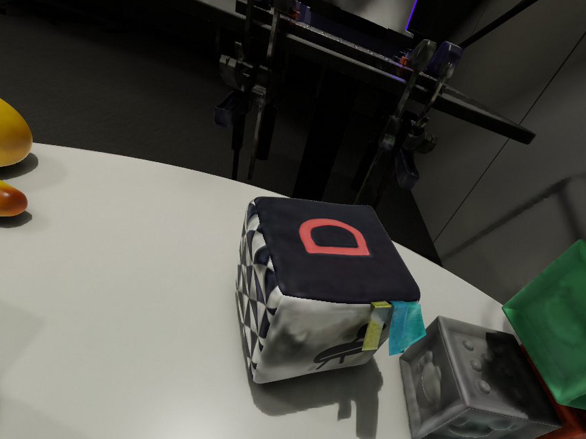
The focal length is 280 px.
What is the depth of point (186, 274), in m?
0.200
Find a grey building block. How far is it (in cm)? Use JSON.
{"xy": [447, 388], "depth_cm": 15.0}
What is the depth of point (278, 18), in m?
0.323
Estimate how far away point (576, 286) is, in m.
0.128
